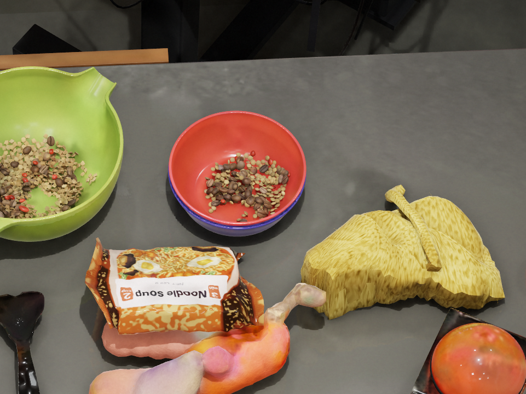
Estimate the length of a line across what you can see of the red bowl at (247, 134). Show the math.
Physical size ≈ 14.0 cm
Edge pixels: (168, 168), (306, 168)
Size in the image = 306 − 168 = 138 px
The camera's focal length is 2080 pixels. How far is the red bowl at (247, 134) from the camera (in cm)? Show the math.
Depth = focal length × physical size ÷ size in the image = 2080 × 14.0 ÷ 138 = 211.0 cm
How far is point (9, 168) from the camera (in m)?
2.15
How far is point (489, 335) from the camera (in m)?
1.92
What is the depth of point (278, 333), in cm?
198.9
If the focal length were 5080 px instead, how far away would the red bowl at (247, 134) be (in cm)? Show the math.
Depth = focal length × physical size ÷ size in the image = 5080 × 14.0 ÷ 138 = 515.4 cm
